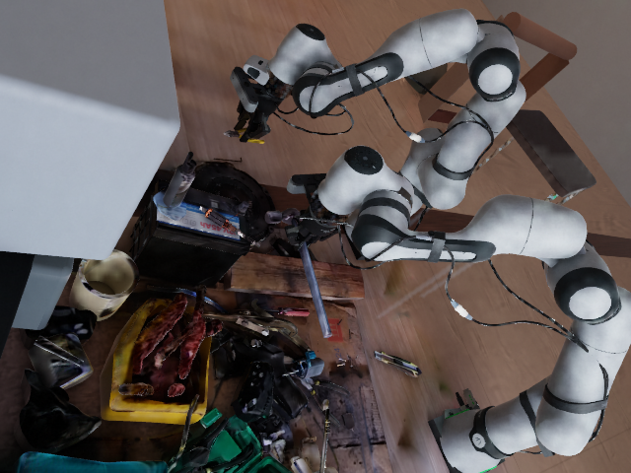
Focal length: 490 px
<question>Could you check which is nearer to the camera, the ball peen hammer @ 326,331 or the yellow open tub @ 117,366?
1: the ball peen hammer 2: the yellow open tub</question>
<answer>2: the yellow open tub</answer>
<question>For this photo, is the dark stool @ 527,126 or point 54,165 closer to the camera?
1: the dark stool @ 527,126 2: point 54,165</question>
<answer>2: point 54,165</answer>
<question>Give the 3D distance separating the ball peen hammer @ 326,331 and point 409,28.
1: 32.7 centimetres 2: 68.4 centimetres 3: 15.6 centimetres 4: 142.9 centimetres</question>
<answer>2: 68.4 centimetres</answer>
